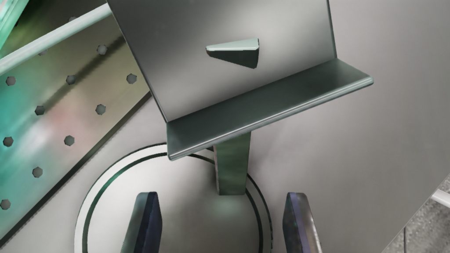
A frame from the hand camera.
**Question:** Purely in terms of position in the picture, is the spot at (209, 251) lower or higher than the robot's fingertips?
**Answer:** Lower.

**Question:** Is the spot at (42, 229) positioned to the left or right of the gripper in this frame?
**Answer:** left

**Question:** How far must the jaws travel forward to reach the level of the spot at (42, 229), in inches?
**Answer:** 1.2

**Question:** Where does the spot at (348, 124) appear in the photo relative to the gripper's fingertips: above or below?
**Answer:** Above.

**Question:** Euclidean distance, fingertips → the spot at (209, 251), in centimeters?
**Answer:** 6.9

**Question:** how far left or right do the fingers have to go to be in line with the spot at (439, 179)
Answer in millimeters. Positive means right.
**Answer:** 128

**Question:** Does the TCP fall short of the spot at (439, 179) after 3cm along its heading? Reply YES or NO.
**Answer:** YES.

